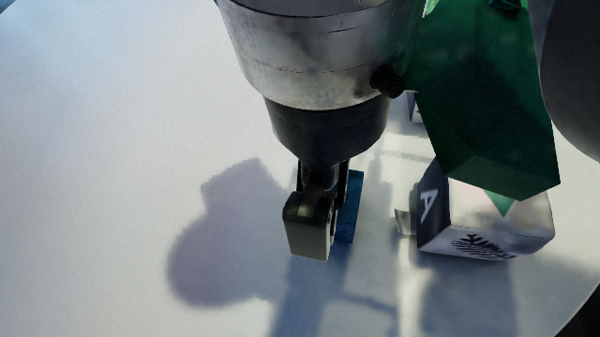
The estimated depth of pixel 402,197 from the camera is 0.351 m.
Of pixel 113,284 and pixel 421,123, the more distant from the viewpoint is pixel 421,123.
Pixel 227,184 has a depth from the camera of 0.378 m.
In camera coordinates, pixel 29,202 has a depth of 0.389 m.
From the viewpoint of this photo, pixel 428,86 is 0.145 m away.
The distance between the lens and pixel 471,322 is 0.286 m.
